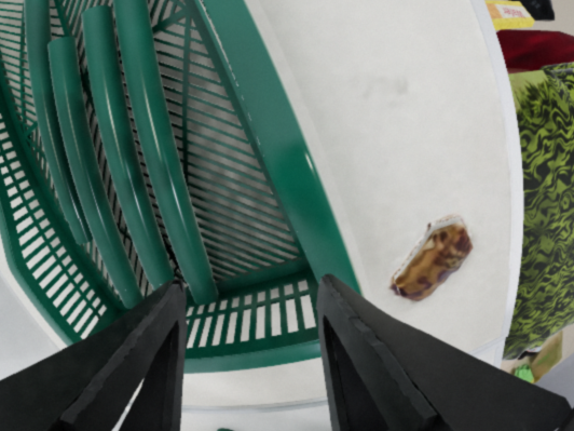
the green pole at pixel [103, 42] depth (from camera): 11.6 cm.
closer to camera (pixel [160, 300] vs pixel [0, 61]): Pixel [160, 300].
viewer distance to pixel [27, 164]: 16.9 cm.
pixel [400, 353] z-depth: 4.7 cm.
pixel [93, 44] camera range: 11.3 cm.
distance camera to pixel [99, 281]: 21.9 cm.
